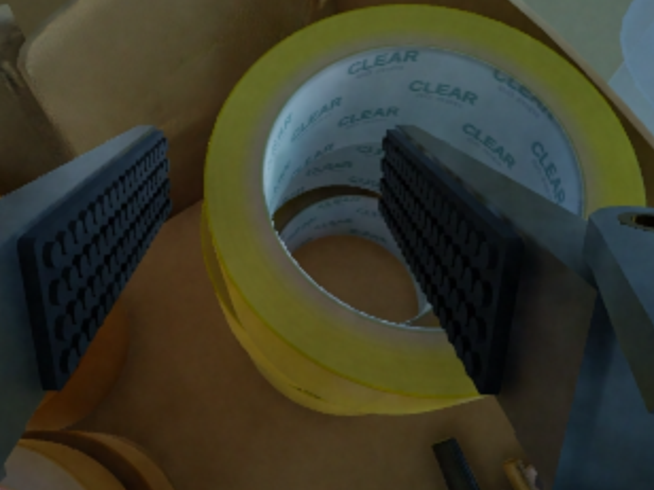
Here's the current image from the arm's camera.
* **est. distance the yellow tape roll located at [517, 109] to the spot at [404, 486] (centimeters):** 21
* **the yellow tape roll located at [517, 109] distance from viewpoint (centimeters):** 17
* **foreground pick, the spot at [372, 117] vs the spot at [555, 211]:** spot at [555, 211]
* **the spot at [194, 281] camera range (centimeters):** 32
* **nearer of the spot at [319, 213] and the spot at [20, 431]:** spot at [20, 431]
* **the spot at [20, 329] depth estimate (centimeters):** 6
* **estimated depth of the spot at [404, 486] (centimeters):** 30
